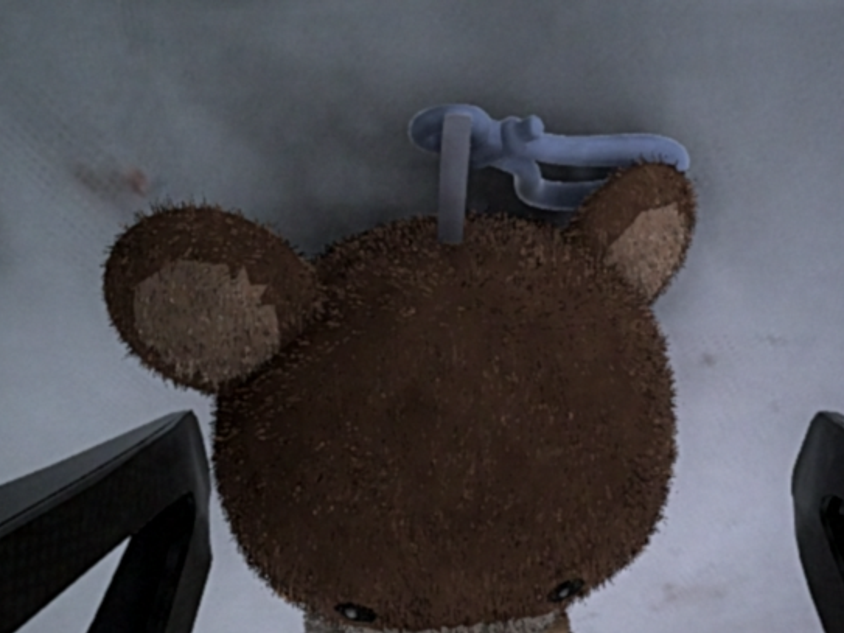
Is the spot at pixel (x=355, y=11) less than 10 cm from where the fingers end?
yes
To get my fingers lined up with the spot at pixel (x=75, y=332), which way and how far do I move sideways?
left by 7.6 cm
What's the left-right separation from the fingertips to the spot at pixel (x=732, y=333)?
right by 4.6 cm
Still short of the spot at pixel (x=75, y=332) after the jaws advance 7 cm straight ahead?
no
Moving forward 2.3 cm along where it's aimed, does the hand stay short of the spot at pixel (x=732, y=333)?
yes
